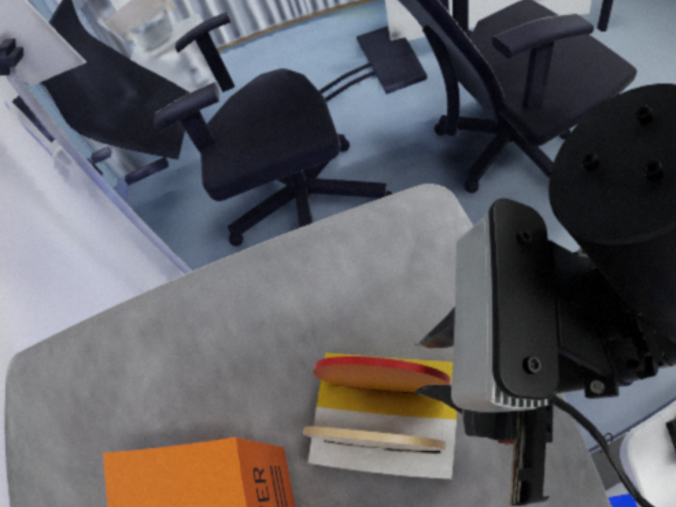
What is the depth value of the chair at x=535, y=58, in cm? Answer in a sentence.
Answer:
The estimated depth of the chair at x=535, y=58 from the camera is 77.8 centimeters.
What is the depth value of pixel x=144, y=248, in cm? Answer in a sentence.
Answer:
The estimated depth of pixel x=144, y=248 from the camera is 119.3 centimeters.
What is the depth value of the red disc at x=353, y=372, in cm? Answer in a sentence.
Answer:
The estimated depth of the red disc at x=353, y=372 from the camera is 28.0 centimeters.
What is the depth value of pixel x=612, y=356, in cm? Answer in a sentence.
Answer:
The estimated depth of pixel x=612, y=356 from the camera is 12.3 centimeters.
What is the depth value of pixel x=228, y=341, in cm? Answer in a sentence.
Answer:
The estimated depth of pixel x=228, y=341 from the camera is 42.1 centimeters.
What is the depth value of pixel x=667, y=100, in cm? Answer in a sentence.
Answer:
The estimated depth of pixel x=667, y=100 from the camera is 7.7 centimeters.
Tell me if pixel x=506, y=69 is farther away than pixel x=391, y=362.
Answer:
Yes
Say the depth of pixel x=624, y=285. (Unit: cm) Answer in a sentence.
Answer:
The photo places pixel x=624, y=285 at a depth of 9.2 centimeters.
